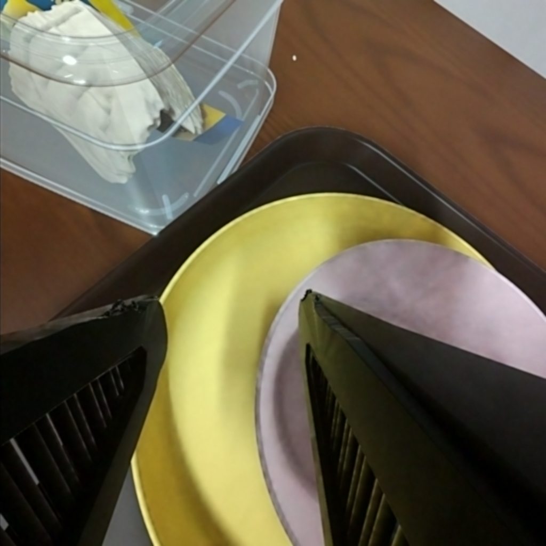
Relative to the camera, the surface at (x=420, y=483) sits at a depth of 2.0cm.
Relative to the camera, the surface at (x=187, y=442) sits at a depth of 12.7cm.
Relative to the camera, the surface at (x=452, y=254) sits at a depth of 12.2cm.
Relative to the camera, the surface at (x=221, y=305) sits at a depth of 14.9cm.
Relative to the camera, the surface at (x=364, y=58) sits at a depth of 24.0cm.
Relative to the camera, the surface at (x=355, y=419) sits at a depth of 3.1cm.
